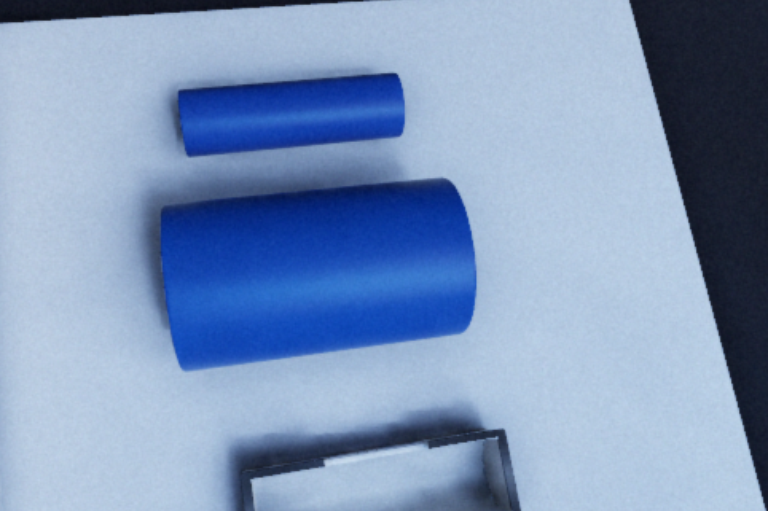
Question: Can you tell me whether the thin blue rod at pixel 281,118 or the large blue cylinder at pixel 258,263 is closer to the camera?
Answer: large blue cylinder

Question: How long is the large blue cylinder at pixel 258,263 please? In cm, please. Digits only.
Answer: 5.7

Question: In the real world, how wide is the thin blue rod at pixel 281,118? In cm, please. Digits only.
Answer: 1.5

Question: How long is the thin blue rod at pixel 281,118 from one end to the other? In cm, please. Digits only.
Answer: 4.9

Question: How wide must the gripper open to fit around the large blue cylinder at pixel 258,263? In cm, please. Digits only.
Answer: 3.2

